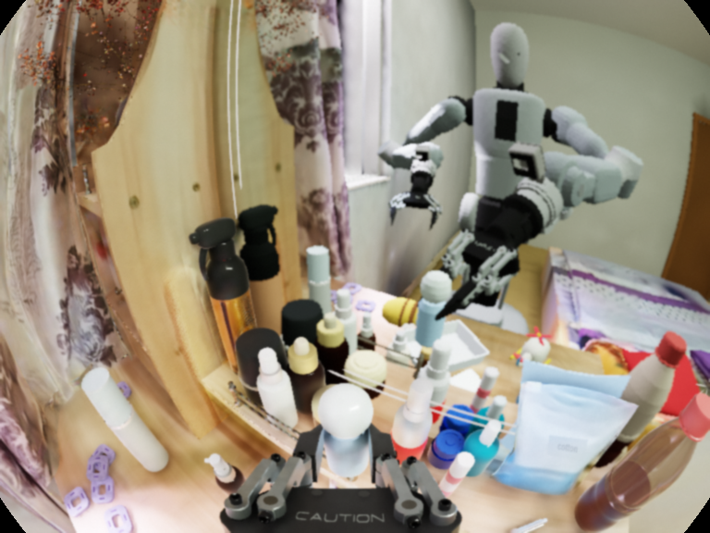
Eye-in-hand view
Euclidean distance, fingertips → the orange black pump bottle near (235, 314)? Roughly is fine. My estimate: 18 cm.
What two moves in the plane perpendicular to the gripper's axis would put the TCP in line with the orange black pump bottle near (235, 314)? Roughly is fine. Go 13 cm to the left and 7 cm up.
